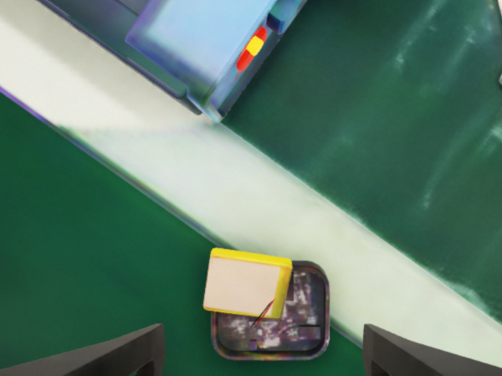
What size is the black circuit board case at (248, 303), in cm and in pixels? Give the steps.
Real size ≈ 5.3 cm
Endpoints: (203, 303), (329, 305)
Size in the image = √((329 − 203)² + (305 − 303)²) = 126 px
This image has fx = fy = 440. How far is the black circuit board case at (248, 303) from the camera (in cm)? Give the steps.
Distance from the camera = focal length × real size / size in the image = 440 × 5.3 / 126 = 18.5 cm
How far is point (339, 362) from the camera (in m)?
0.205
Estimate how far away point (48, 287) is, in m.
0.200
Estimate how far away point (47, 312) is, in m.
0.200
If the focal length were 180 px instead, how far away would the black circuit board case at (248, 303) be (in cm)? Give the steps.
Distance from the camera = focal length × real size / size in the image = 180 × 5.3 / 126 = 7.6 cm
